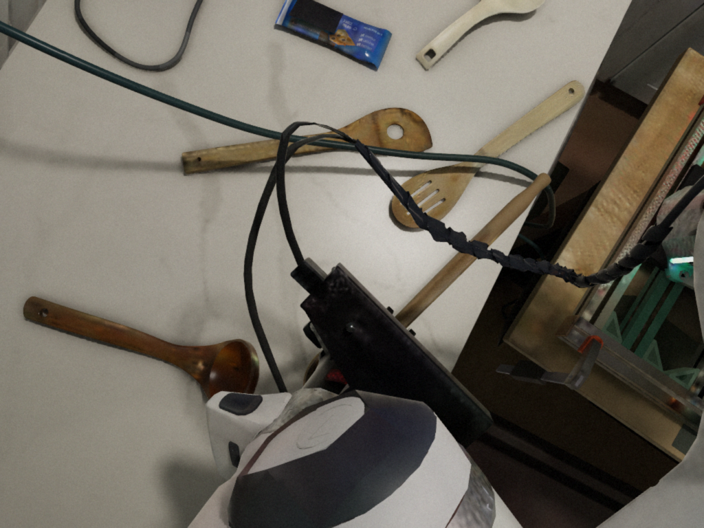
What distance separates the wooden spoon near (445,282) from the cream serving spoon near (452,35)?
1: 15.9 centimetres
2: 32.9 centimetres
2
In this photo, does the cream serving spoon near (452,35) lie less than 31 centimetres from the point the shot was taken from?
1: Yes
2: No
2
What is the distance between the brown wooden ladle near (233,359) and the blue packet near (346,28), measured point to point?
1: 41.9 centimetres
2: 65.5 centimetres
1
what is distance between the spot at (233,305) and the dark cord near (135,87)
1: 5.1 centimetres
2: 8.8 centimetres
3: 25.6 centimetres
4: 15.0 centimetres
3
